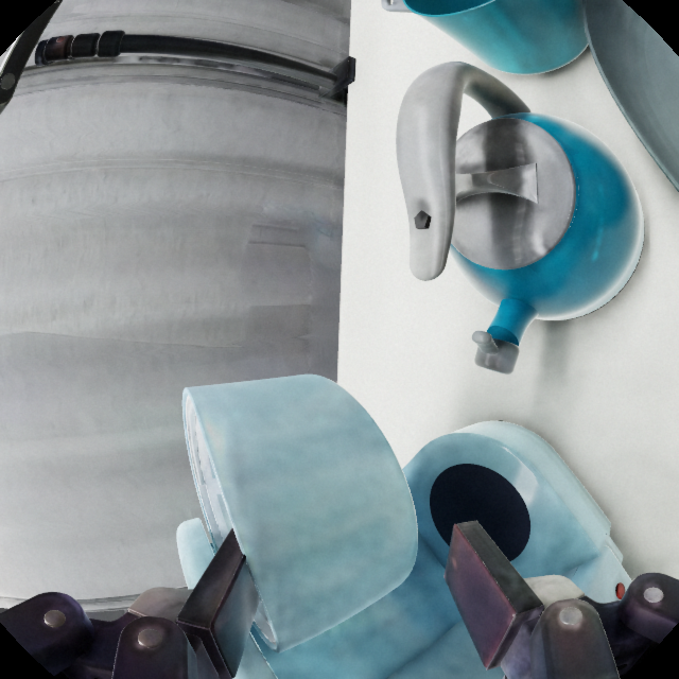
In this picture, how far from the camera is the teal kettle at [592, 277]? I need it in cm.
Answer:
It's roughly 9.8 centimeters from the lens.
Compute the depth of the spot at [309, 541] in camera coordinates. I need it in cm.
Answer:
It's 6.4 centimeters away.
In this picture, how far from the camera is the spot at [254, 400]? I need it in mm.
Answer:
Its depth is about 93 millimeters.
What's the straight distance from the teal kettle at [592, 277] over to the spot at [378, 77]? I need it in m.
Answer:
My estimate is 0.304 meters.
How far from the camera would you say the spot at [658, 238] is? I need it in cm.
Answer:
Looks like 9.2 centimeters.
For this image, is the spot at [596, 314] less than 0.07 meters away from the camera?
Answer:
no
